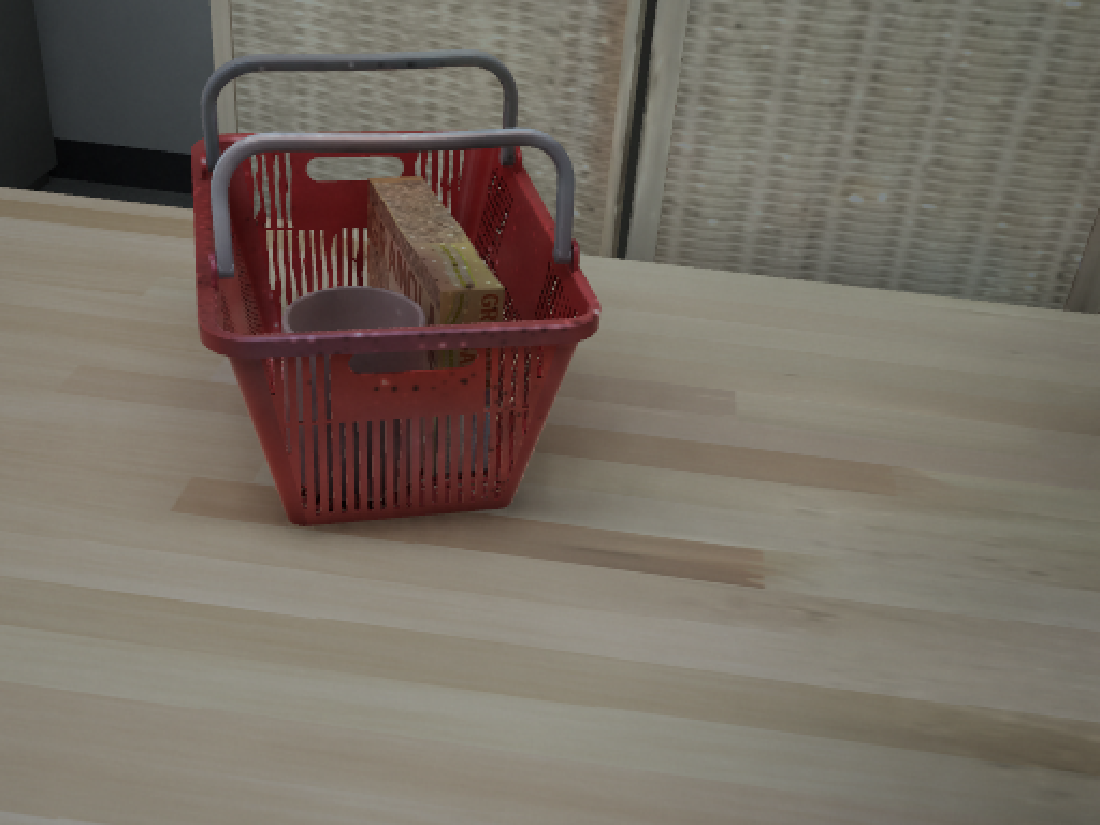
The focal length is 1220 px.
The width of the red basket at pixel (x=224, y=325) is about twenty centimetres.
